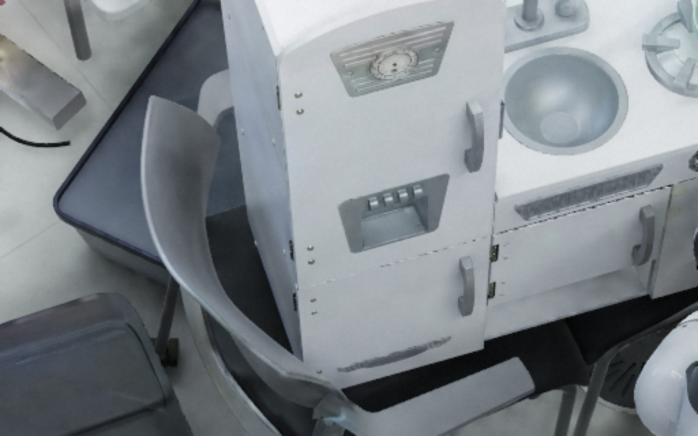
Operator: If I drew a straight line from the spot at pixel [672, 225] to the spot at pixel [109, 149], how long would it be? Measure in feet. Round it.
Robot: 4 ft
Operator: If I drew a straight line from the sink basin @ [581, 111] to the spot at pixel [458, 135], how long would it be? Measure in feet. Round it.
Robot: 1 ft
Operator: If I drew a straight line from the door @ [556, 250] to the spot at pixel [502, 117], how long would it be? Measure in feet. Round it.
Robot: 1 ft
Operator: Report the depth value at the door @ [556, 250]. Measure in feet. Round it.
Robot: 9 ft
